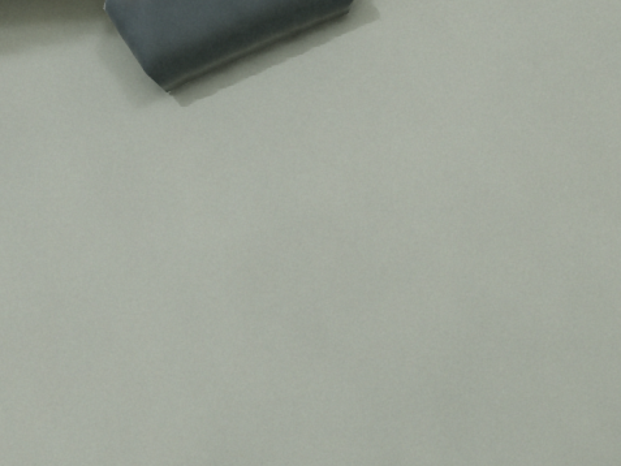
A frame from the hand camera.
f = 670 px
Using depth, how far is the point at (236, 12) from the point at (236, 18)? Around 0.5 cm.
How far from the camera would you say the point at (190, 68) is? Around 59.1 cm.
How far does the camera sit from the point at (242, 38)? Around 59.2 cm.
Please tell me the depth of the point at (173, 76) as seen from the camera. Around 58.8 cm.
Let me know the depth of the point at (236, 12). Around 57.4 cm.
Tell me how far into the scene the point at (218, 26) sits, measured from the camera. Around 57.1 cm.
Measure the point at (184, 21) to the point at (242, 38), straight line. Around 5.5 cm.
